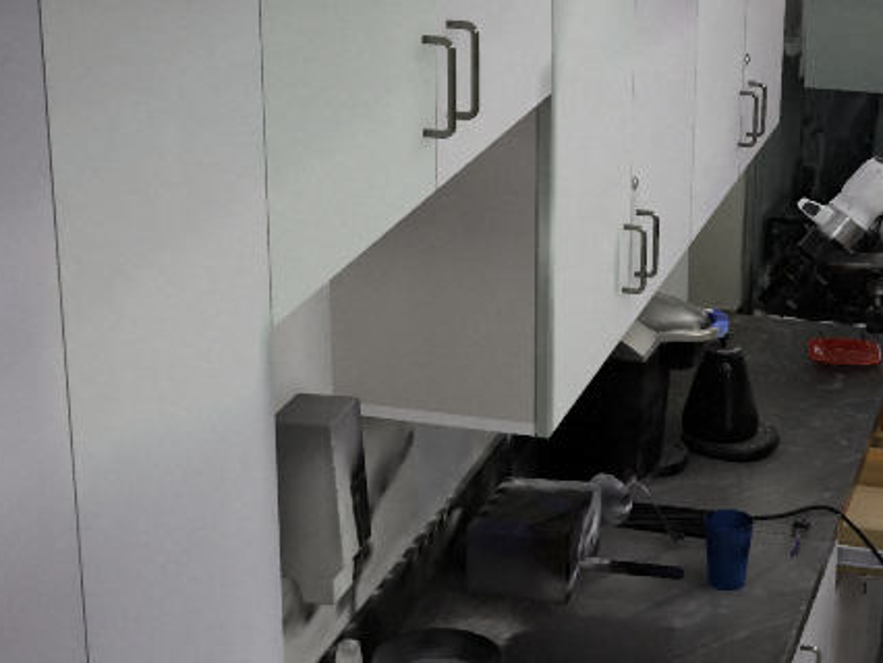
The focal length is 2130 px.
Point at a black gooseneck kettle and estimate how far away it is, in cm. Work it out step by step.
Location: (722, 405)
Edges: (720, 358), (720, 442)
Apparent size = 442 - 358 = 84 px
True size ≈ 15.8 cm
Depth = focal length × true size / apparent size = 2130 × 15.8 / 84 = 400.6 cm
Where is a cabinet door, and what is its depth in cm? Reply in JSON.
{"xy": [388, 173], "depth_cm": 219.4}
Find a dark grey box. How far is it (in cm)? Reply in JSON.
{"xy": [523, 537], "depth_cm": 341.9}
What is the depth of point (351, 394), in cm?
301.1
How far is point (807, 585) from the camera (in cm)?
351.4
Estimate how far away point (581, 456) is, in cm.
387.7
